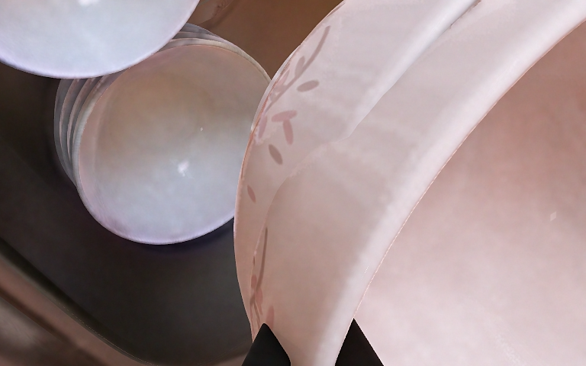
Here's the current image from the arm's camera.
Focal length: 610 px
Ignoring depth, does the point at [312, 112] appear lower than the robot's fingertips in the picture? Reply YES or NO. NO
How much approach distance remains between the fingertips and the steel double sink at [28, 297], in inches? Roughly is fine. 4
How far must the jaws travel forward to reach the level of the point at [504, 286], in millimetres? 49
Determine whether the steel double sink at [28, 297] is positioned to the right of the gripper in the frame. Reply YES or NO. NO
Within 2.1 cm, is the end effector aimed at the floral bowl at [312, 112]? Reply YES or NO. NO
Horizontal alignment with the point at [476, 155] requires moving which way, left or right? right
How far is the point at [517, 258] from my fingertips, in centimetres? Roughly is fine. 8
